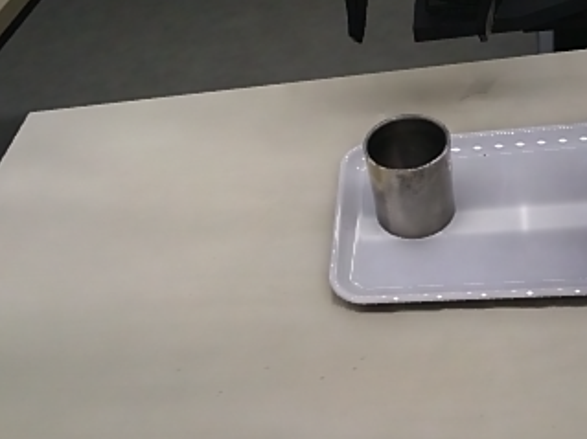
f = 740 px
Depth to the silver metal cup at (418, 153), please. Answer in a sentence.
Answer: I'd estimate 0.646 m.
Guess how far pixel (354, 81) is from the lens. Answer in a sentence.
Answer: It's 0.809 m away.
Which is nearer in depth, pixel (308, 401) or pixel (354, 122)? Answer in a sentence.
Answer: The closer one is pixel (308, 401).
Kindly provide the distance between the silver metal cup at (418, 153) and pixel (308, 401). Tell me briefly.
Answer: Estimated: 0.237 m.
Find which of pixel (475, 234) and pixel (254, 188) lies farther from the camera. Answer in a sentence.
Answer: I think pixel (254, 188).
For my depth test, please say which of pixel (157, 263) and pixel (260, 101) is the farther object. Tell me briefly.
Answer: pixel (260, 101)
